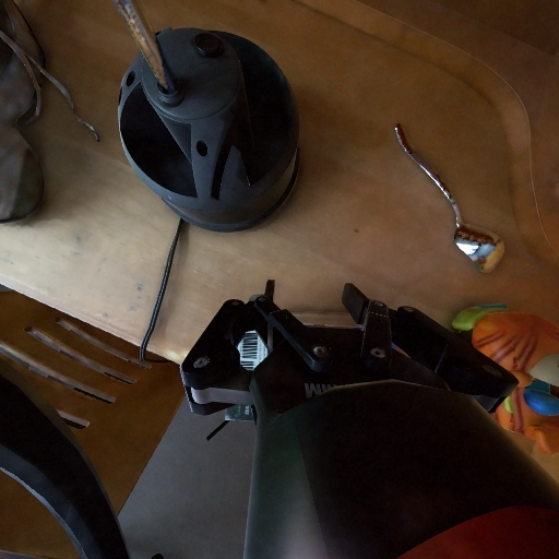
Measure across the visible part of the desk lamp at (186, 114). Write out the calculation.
Real span: about 14.8 cm
Opposite edges: (119, 118), (297, 110)
Span in pixels = sqrt((297 - 119)^2 + (118 - 110)^2) = 178 px
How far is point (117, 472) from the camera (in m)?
0.21
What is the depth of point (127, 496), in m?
0.19
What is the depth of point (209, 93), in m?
0.12
